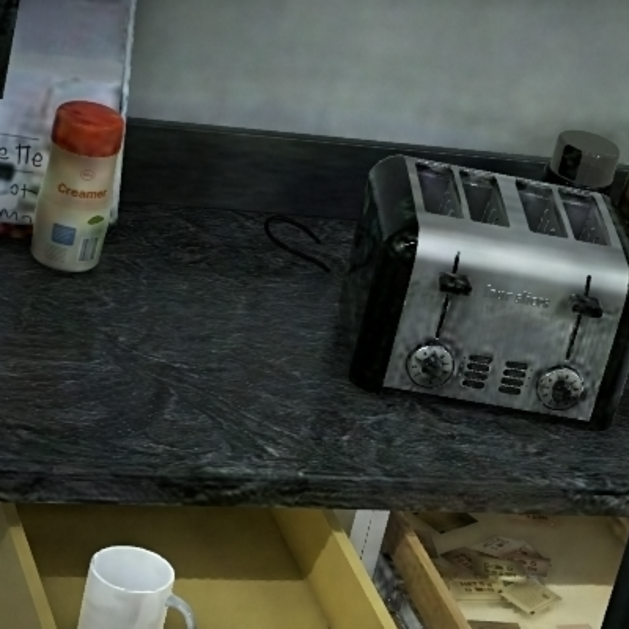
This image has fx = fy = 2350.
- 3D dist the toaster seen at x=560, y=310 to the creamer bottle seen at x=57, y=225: 0.54 meters
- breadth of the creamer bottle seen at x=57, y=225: 0.08 meters
